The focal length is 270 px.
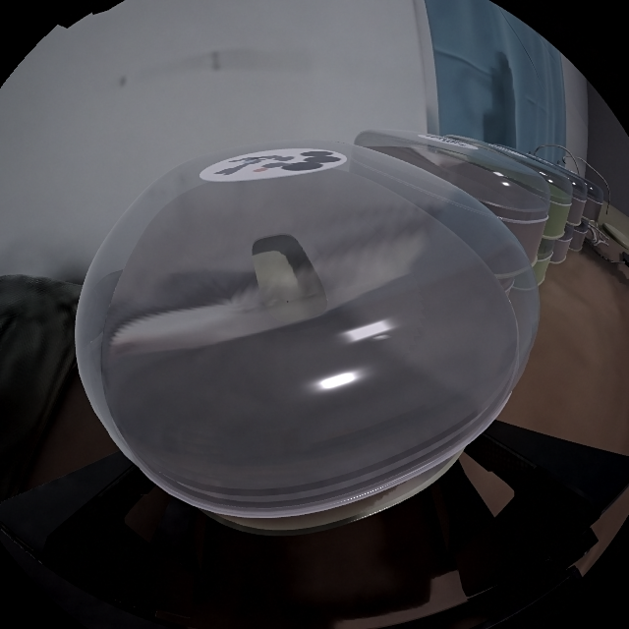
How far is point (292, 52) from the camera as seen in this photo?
0.547 ft

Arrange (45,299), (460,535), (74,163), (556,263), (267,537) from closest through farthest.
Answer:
(460,535) < (267,537) < (45,299) < (74,163) < (556,263)

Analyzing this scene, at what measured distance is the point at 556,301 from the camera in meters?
0.167

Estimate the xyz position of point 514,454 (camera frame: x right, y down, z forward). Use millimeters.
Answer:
(44, 31, 41)

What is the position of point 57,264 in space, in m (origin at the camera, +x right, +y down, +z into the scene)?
(-0.229, -0.044, 0.156)

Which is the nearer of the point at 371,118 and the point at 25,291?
the point at 25,291

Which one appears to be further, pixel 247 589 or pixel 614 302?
pixel 614 302

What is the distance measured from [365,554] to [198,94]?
31.1cm

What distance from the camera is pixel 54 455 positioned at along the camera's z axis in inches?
3.41

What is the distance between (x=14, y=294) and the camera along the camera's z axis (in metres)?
0.086

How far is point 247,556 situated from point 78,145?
288 millimetres

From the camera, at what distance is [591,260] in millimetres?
224

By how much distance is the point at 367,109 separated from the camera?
9.22 inches

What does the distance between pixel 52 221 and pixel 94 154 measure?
6.7 centimetres

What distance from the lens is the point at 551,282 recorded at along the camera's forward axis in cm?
18.6

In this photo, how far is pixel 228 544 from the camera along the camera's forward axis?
0.240ft

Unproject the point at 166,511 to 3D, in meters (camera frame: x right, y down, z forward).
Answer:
(-0.050, 0.067, 0.064)

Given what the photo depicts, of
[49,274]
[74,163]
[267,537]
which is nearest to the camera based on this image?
[267,537]

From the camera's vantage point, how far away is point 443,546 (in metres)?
0.068

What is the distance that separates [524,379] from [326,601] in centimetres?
15.0

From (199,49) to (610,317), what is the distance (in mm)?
457

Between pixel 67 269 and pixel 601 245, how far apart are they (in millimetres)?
763

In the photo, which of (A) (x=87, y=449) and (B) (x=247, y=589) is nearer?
(B) (x=247, y=589)
